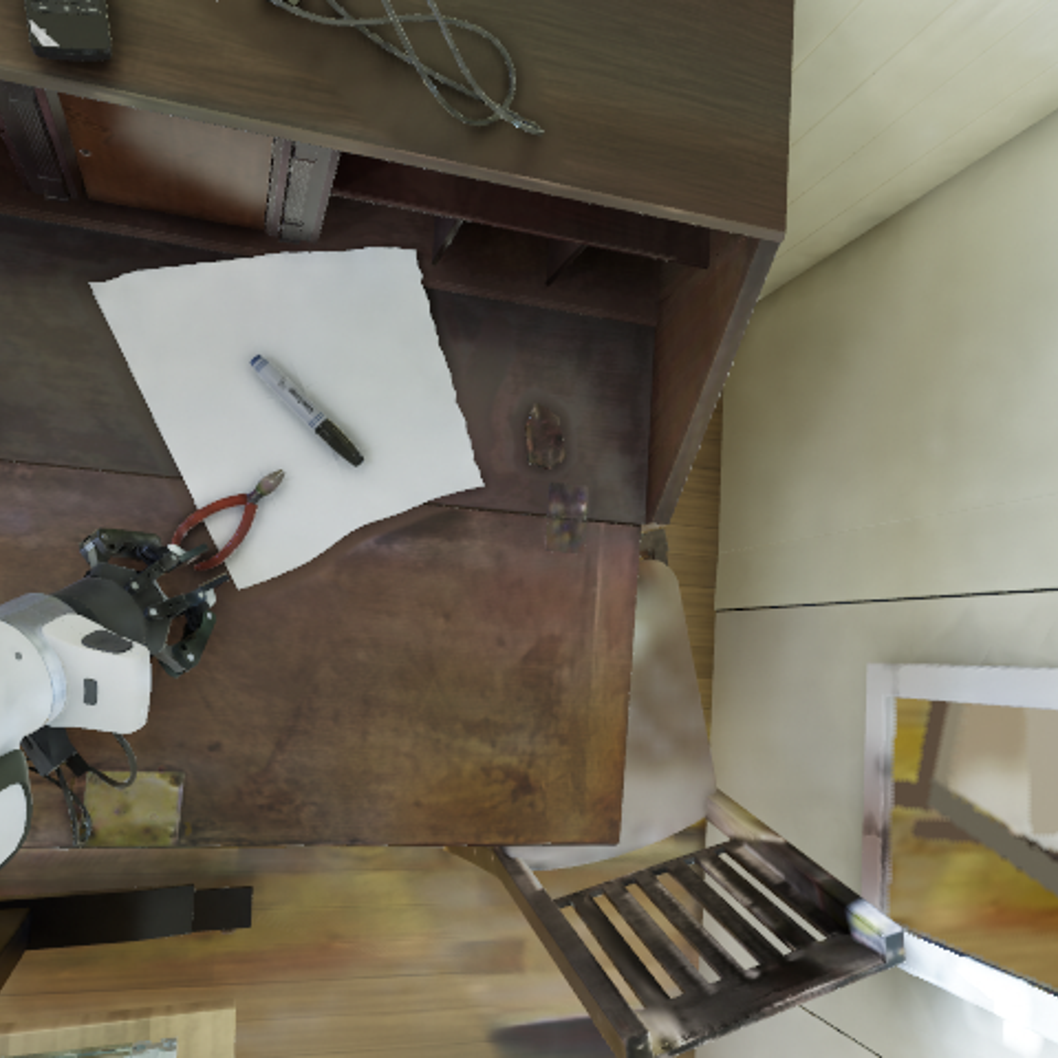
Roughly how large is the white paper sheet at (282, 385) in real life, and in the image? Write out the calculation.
Actual size ≈ 27.6 cm
Opposite edges: (163, 438), (431, 320)
Apparent size = √((431 - 163)² + (438 - 320)²) = 293 px
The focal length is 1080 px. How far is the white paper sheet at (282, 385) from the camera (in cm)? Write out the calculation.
Distance from the camera = focal length · actual size / apparent size = 1080 · 27.6 / 293 = 101.7 cm
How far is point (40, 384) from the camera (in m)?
0.956
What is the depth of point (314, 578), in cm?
102.6
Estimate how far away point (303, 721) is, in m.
1.015
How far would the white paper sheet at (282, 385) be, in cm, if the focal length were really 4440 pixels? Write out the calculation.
Distance from the camera = focal length · actual size / apparent size = 4440 · 27.6 / 293 = 418.2 cm
